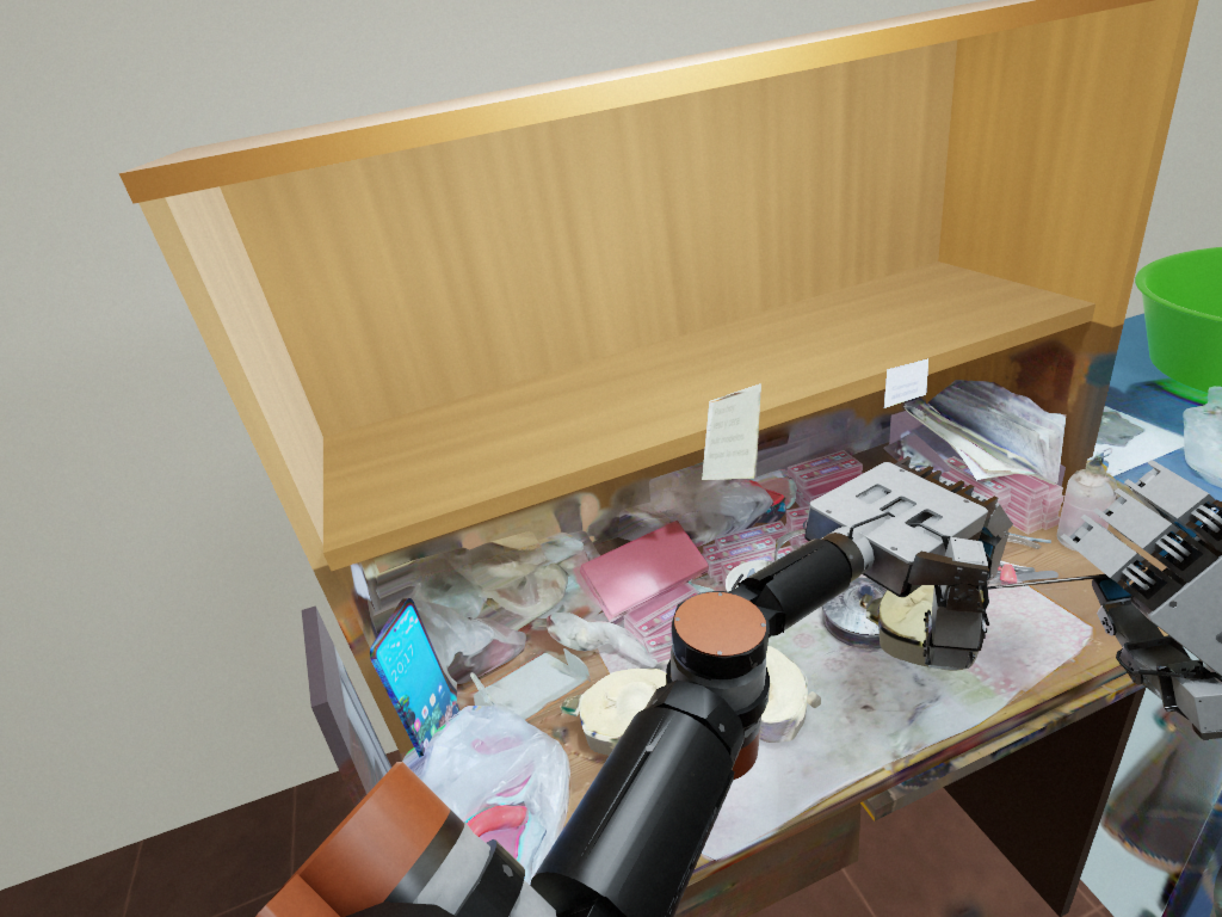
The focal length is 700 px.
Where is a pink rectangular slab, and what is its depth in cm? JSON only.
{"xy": [640, 567], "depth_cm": 85.2}
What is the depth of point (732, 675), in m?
0.471
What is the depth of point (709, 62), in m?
0.523
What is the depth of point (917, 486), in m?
0.618
